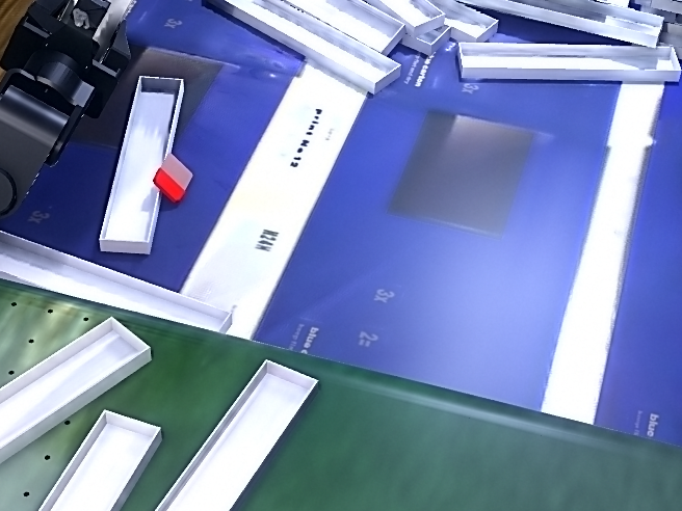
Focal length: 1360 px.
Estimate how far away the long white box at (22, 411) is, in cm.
127.4
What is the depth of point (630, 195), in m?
1.684
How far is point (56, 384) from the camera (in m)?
1.247
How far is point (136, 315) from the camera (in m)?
1.327
